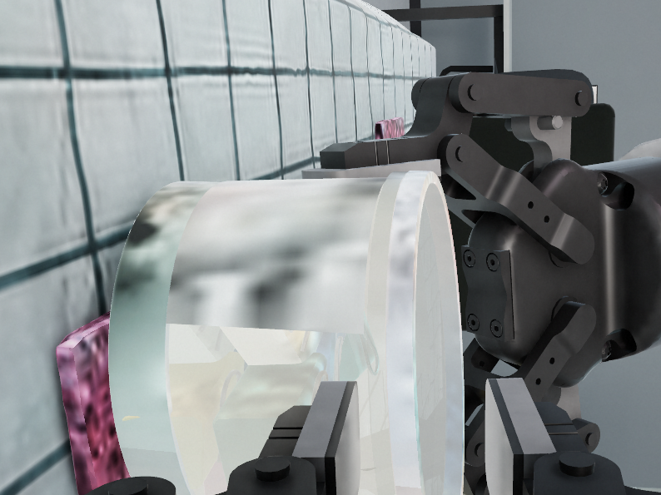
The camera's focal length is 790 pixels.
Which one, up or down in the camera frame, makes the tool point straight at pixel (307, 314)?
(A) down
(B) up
(B) up
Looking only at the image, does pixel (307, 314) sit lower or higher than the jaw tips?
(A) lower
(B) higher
(B) higher
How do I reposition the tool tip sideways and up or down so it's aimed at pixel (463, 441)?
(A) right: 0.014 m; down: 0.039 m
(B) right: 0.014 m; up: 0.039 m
(A) right: 0.014 m; down: 0.039 m
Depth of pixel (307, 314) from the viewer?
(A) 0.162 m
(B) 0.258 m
(A) 0.162 m
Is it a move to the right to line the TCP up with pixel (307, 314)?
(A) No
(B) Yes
(A) No
